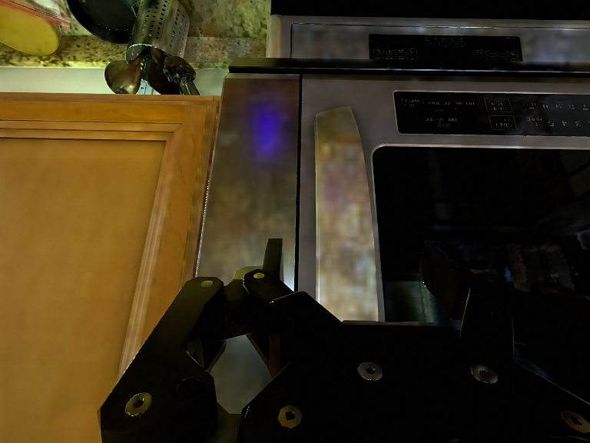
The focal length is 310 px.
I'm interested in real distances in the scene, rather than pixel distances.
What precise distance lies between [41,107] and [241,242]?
1.123 ft

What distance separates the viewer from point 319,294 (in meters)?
0.18

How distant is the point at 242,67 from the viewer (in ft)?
1.02

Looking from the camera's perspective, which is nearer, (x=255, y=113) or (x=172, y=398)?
(x=172, y=398)

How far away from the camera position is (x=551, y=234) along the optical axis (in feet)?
0.77

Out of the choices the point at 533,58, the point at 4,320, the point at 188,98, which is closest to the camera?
the point at 4,320

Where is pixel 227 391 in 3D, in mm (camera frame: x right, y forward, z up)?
(-43, 196, -109)

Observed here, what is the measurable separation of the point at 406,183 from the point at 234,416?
0.730 ft

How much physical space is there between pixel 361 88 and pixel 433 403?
27.6 centimetres

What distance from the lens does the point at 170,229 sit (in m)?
0.32

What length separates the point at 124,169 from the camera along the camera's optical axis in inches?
14.03

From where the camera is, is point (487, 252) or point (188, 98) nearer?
point (487, 252)

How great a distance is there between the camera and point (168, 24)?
718 mm

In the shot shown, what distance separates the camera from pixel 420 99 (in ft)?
0.93

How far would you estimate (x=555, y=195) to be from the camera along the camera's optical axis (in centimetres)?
24.7

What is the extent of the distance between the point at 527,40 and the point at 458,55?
0.509ft

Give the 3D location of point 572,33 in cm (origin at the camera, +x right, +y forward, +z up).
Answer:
(59.0, 64.9, 39.9)
